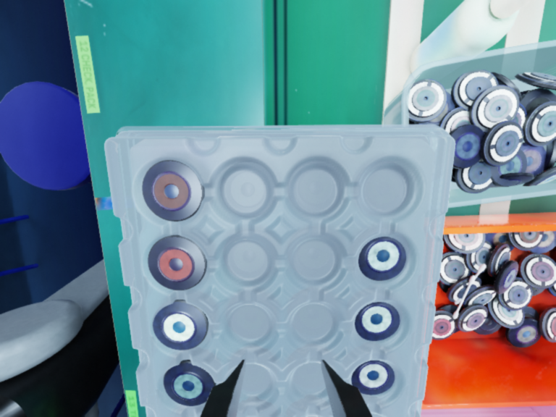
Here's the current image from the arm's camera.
finger-to-surface at (459, 144) gap ... 11 inches.
jaw tip to the speaker at pixel (388, 253) distance ... 5 inches.
range to the tray at pixel (295, 300) ... 6 inches.
TCP centering move for the surface at (198, 14) ... Left by 4 inches / up by 15 inches.
tool tip to the surface at (11, 396) along axis ... 5 inches.
